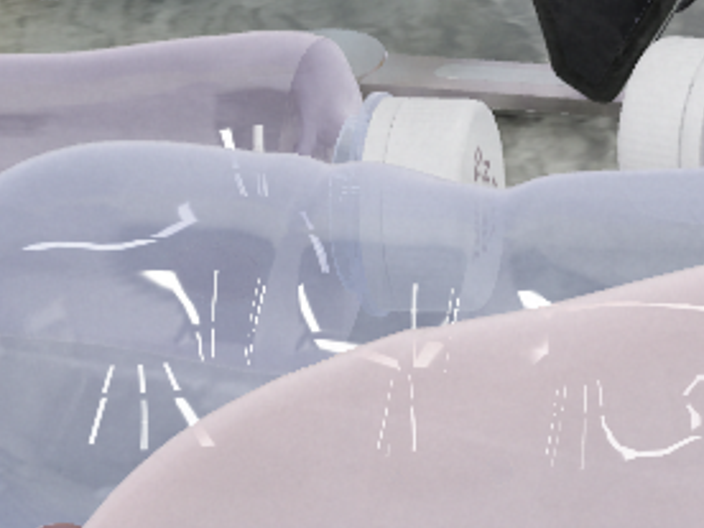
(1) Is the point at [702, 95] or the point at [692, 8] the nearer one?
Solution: point at [702, 95]
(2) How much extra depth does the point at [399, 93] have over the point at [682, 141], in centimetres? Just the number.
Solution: 10.6
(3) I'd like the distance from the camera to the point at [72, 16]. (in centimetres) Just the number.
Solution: 71.9
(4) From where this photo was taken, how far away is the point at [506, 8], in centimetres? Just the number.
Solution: 69.8
